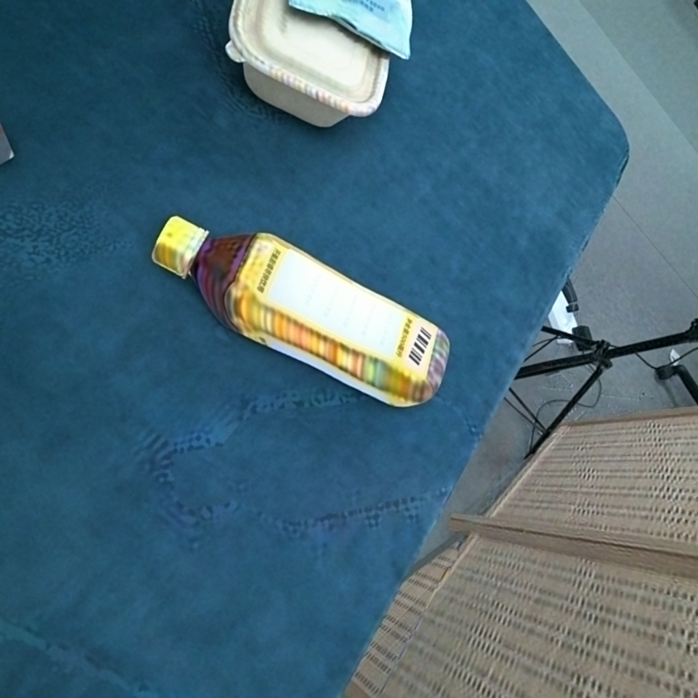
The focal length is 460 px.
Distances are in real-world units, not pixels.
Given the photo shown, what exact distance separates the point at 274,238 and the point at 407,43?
0.718 ft

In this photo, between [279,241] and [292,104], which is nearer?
[279,241]

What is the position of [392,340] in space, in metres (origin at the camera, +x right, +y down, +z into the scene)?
(0.030, -0.006, 0.314)

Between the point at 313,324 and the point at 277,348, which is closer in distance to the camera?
the point at 313,324

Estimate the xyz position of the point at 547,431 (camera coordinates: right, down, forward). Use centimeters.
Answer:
(55.3, 22.9, 127.3)

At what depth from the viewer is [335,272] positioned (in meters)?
0.31

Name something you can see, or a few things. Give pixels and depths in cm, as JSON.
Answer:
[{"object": "drink bottle", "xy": [251, 291], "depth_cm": 27.9}, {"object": "black stand", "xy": [602, 354], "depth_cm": 101.3}]

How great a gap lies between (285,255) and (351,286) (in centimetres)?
4.9

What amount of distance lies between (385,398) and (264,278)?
0.13m

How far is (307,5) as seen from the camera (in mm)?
340

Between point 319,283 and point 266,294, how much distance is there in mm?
37

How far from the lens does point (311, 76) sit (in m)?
0.35

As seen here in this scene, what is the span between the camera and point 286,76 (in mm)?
334

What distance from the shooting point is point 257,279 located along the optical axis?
0.921 feet

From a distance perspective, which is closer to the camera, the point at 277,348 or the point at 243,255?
the point at 243,255

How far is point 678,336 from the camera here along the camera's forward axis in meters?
0.88

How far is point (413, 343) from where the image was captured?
32.1 centimetres

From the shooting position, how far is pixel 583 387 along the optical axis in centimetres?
110.9
